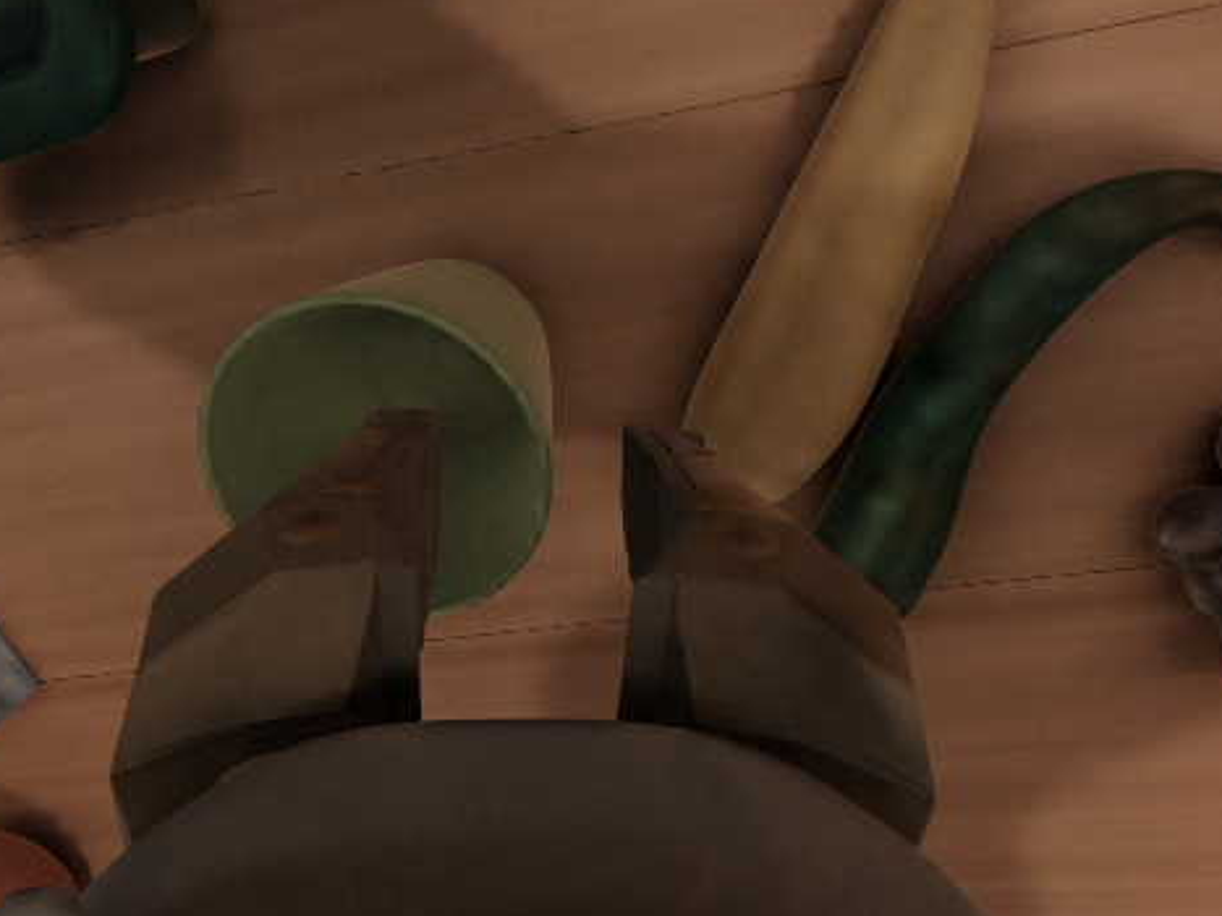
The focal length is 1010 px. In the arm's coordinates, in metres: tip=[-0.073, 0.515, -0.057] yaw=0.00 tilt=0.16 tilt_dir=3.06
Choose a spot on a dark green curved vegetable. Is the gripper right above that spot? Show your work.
Dark green curved vegetable: at (1008, 302)
Spot straight below the gripper: (544, 470)
Gap right in the image: about 0.103 m
Gap up in the image: about 0.025 m
Image right, in the arm's axes = (cos(yaw), sin(yaw)) = (cos(0.00), sin(0.00)) = (1.000, 0.000)
Image up, in the arm's axes = (-sin(yaw), cos(yaw)) = (0.000, 1.000)
Move = gap right * image right + gap up * image up = 0.103 * (1.000, 0.000) + 0.025 * (0.000, 1.000) = (0.103, 0.025) m
Target = tip + move = (-0.073, 0.515) + (0.103, 0.025) = (0.030, 0.540) m
Distance to move = sqrt(0.103^2 + 0.025^2) = 0.106 m
Lined up (within 0.02 m)? 0.106 >= 0.02, so no
